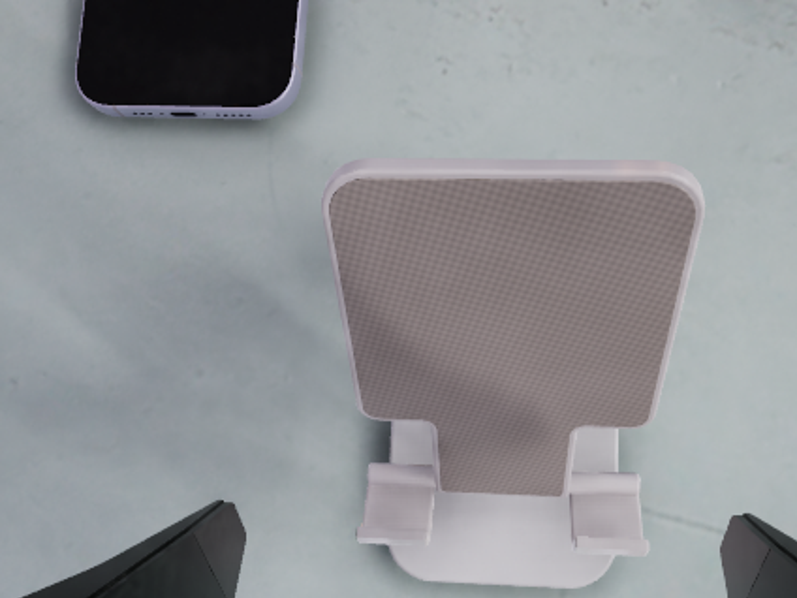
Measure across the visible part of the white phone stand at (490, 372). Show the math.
Real size: about 6.3 cm
Endpoints: (349, 371), (665, 374)
Size in pixels = sqrt((665 - 349)^2 + (374 - 371)^2) = 316 px
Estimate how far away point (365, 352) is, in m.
0.168
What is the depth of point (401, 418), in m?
0.183
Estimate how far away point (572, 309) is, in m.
0.155
